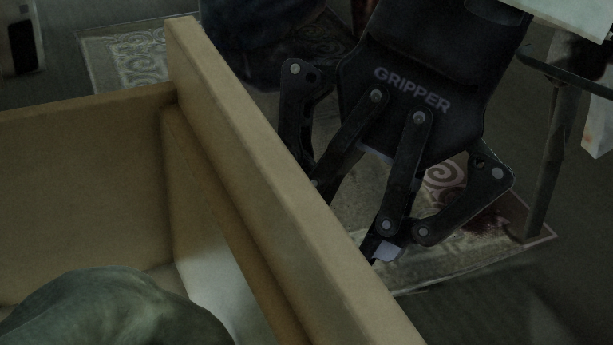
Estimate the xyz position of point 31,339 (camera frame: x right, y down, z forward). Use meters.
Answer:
(-0.106, 0.064, 0.286)

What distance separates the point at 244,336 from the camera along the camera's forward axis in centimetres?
37.2

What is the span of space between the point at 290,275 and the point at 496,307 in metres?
0.984

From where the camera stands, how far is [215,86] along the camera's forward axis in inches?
15.24

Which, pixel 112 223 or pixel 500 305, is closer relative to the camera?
pixel 112 223

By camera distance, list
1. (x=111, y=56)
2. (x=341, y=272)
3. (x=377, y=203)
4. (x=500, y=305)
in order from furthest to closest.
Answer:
1. (x=111, y=56)
2. (x=377, y=203)
3. (x=500, y=305)
4. (x=341, y=272)

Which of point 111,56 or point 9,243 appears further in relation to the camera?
point 111,56

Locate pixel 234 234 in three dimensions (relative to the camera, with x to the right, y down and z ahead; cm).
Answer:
(-3.6, 3.1, 36.7)

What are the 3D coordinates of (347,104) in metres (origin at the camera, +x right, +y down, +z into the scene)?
(0.022, -0.036, 0.390)

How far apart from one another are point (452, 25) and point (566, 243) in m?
1.105

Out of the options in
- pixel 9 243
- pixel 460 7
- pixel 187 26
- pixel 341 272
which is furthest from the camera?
pixel 9 243

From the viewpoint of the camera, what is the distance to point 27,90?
1.776 metres

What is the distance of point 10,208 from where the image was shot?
1.500 feet

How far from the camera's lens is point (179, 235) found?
0.490 meters

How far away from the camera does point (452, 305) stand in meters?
1.234

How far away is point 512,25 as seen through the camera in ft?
0.983

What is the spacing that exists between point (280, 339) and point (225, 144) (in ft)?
0.357

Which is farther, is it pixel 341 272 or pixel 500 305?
pixel 500 305

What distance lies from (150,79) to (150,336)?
1.514 m

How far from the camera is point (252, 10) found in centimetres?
187.5

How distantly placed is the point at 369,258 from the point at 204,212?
9.1 centimetres

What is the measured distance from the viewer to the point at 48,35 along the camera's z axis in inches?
78.99

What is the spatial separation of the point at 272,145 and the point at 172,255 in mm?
216
